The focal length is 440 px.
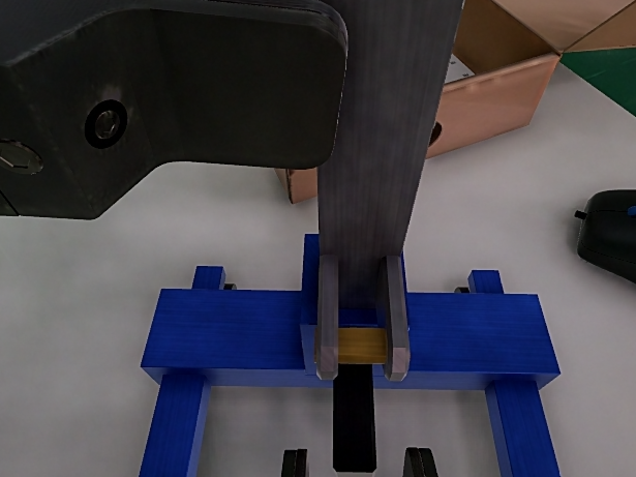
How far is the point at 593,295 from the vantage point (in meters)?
0.223

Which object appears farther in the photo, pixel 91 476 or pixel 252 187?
pixel 252 187

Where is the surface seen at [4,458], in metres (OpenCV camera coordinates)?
(-0.129, 0.090, 0.187)

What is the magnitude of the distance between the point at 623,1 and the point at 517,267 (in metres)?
0.283

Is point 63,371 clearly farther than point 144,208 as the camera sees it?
No

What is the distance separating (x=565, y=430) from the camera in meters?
0.187

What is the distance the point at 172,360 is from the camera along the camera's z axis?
0.163m

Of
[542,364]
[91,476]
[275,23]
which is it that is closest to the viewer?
[275,23]

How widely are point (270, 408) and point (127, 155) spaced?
16.4 centimetres

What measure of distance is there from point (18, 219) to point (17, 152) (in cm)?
25.6

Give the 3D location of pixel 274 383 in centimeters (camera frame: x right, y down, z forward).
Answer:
(-1.7, 5.6, 17.4)

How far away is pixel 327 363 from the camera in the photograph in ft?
0.311

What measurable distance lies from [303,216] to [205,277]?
3.07 inches

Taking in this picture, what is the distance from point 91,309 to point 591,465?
0.236 m

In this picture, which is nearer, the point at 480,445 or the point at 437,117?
the point at 480,445

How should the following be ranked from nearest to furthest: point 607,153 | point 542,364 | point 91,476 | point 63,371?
point 542,364 < point 91,476 < point 63,371 < point 607,153

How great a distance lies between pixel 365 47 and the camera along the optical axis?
0.061 meters

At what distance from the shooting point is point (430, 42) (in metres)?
0.060

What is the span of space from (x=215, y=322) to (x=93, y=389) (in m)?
0.077

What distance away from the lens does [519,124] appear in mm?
289

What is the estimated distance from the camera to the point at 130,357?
0.210 meters

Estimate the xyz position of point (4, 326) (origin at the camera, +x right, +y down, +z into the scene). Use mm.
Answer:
(-153, 43, 220)

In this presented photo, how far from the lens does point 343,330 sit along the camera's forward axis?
0.330ft
